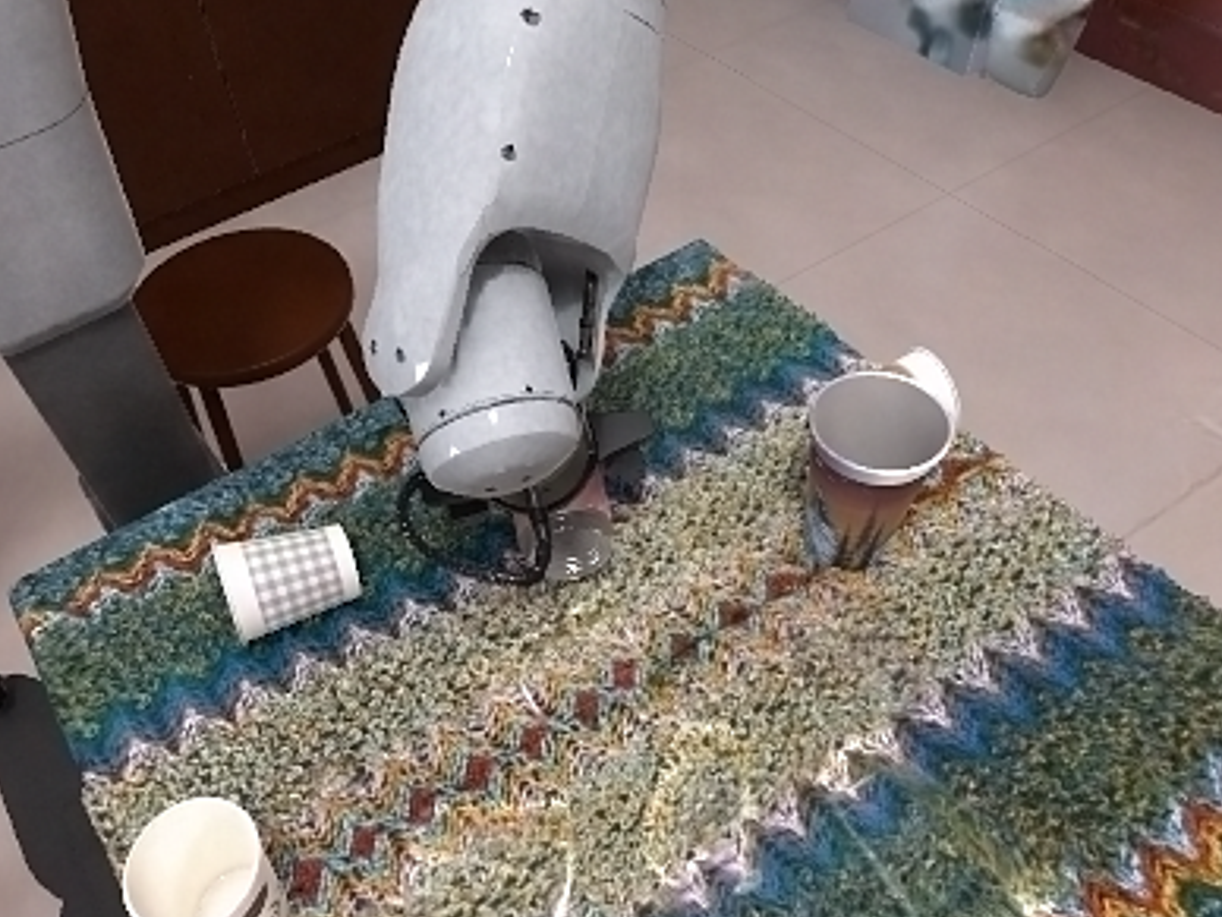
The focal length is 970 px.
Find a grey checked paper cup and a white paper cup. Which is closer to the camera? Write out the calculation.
Grey checked paper cup: at (272, 571), depth ≈ 64.8 cm
White paper cup: at (184, 887), depth ≈ 56.0 cm
Compare the depths: 56.0 < 64.8
Closer: white paper cup
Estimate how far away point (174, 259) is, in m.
1.40
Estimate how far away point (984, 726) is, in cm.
60.9
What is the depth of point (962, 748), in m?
0.60
